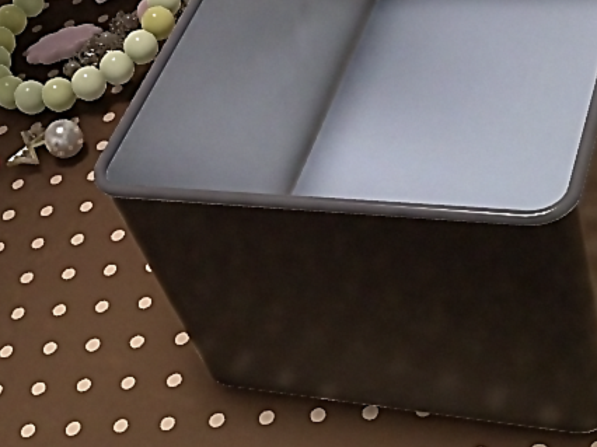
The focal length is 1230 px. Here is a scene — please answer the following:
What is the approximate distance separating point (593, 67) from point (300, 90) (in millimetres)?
78

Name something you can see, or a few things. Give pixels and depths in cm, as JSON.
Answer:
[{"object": "metal box", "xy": [446, 117], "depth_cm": 32.9}, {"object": "light green bead bracelet", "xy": [138, 45], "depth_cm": 36.5}, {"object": "pearl drop earring", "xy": [70, 139], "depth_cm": 35.5}]

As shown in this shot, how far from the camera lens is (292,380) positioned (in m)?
0.275

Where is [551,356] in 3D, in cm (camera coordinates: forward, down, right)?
(23.5, 2.6, 4.9)

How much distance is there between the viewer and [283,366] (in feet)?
0.892

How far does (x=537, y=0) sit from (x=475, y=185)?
0.072 meters

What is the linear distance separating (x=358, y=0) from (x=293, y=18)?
0.149ft

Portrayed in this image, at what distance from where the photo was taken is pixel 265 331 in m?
0.263

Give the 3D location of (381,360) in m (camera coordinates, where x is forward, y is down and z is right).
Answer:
(0.257, 0.029, 0.017)

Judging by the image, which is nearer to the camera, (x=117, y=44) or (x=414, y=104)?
(x=414, y=104)

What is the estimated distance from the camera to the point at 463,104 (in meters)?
0.330

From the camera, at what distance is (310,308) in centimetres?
25.0

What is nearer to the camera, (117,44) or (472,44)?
(472,44)

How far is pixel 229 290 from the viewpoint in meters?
0.255

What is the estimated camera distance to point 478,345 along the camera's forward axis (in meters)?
0.241

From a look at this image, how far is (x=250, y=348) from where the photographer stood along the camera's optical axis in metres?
0.271

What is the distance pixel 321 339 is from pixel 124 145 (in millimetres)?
58

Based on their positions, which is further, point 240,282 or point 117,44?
point 117,44
